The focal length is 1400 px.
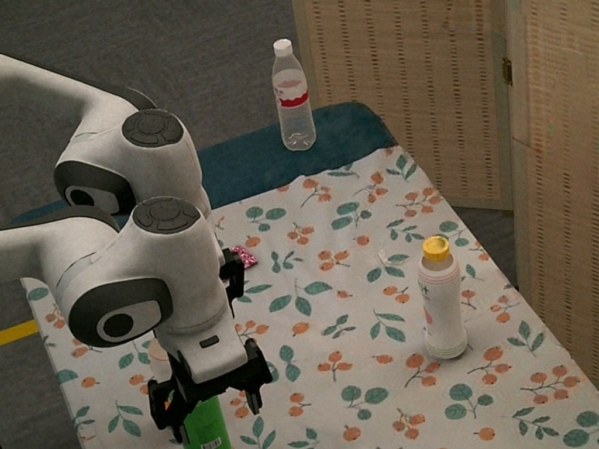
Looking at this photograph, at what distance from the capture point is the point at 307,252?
93.36 inches

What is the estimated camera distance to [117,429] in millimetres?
2127

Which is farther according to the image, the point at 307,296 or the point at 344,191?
the point at 344,191

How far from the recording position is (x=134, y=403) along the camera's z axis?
216.3 centimetres

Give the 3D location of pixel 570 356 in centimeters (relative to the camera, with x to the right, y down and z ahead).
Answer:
(40.7, 19.9, 210.7)

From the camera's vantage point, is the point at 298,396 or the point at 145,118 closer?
the point at 145,118

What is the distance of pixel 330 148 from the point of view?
2.581 m

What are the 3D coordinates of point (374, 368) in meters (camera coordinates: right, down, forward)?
(0.114, 0.221, 2.147)

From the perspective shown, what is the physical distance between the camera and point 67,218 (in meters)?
1.538

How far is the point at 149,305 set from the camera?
4.813 ft

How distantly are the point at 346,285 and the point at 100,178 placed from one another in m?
0.730

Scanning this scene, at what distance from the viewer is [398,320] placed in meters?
2.217

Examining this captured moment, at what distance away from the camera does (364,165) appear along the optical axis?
8.293ft

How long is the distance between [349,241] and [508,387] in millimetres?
430

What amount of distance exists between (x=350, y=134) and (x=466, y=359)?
0.623 metres

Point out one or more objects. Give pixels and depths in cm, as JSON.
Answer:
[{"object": "white bottle", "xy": [434, 292], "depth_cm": 204.1}, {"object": "clear water bottle", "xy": [296, 90], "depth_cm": 249.5}]

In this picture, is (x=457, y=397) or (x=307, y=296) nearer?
(x=457, y=397)

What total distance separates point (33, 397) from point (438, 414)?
146.3 cm
